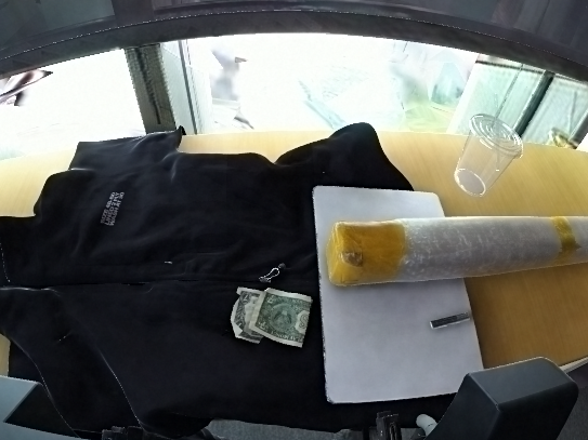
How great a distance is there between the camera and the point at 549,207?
0.569 m

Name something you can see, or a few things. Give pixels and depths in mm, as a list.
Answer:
- clear plastic cup (485,167): 501 mm
- long roll (431,242): 397 mm
- banknote (283,317): 399 mm

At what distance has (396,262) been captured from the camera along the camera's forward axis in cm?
38.7

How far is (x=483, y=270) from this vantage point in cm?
41.9

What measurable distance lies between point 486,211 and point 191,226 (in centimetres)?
46.7

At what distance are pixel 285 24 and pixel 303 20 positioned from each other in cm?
2.9

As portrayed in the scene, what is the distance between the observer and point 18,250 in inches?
15.51

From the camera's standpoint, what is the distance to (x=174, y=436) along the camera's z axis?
320 mm

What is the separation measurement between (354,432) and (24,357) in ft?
1.346

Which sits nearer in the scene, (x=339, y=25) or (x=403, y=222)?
(x=403, y=222)

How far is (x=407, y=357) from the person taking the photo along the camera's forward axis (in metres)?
0.373

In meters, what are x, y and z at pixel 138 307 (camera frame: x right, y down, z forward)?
(-0.187, 0.105, 0.394)

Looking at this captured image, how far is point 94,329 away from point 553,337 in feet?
2.044

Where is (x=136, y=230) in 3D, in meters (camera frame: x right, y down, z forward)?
(-0.209, 0.013, 0.448)

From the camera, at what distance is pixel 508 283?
0.465 metres

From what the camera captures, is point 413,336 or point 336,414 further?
point 413,336

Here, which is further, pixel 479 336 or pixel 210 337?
pixel 479 336

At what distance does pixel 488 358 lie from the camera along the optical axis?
1.303 ft
